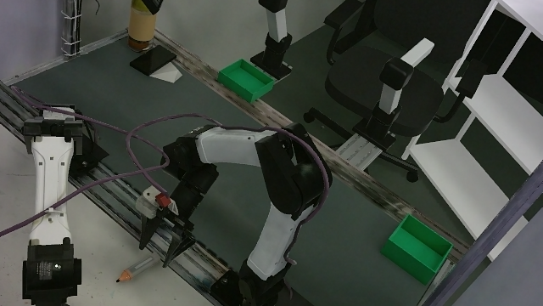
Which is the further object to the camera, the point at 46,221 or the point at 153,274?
the point at 153,274

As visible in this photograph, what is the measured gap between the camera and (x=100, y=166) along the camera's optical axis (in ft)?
4.408

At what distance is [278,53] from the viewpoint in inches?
68.47

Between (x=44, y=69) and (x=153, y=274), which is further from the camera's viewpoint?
(x=44, y=69)

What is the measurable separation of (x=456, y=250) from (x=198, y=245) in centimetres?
67.6

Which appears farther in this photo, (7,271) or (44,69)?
(44,69)

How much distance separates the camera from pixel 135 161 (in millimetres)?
984

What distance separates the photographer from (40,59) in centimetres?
156.8

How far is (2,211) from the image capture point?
119.4 cm

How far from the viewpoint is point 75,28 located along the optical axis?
1.539 metres

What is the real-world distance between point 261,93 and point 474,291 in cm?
87.8

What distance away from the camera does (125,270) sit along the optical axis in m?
1.149

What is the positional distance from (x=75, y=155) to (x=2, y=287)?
1.131ft

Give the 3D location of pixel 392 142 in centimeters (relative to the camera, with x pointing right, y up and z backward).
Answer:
(35.8, 3.1, -167.3)

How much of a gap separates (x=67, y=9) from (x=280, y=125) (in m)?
0.653

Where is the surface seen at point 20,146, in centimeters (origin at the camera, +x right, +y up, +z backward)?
(-59.0, 1.5, -132.9)

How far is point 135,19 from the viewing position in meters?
1.601

